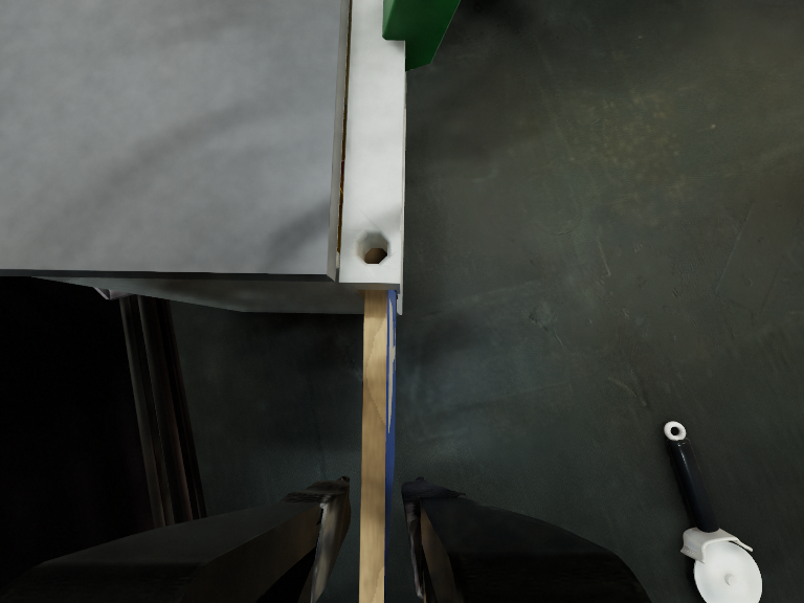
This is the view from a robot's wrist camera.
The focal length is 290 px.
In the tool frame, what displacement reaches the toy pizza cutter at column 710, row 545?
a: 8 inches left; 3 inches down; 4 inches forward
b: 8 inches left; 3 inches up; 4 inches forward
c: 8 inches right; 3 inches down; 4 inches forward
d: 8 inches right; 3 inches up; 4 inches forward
c
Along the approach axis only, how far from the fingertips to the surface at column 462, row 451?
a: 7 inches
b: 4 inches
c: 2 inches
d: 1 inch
b
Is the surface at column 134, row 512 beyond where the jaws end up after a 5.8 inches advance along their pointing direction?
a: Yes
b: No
b
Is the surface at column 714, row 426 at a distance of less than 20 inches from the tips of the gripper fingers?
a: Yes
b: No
a
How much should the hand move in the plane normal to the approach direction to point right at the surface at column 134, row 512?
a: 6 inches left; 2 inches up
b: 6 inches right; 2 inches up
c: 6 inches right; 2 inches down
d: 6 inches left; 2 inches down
d
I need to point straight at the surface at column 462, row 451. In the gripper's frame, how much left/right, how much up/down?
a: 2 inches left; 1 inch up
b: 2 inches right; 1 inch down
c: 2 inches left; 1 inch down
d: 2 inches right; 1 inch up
b
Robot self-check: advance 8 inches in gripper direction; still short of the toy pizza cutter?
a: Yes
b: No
b
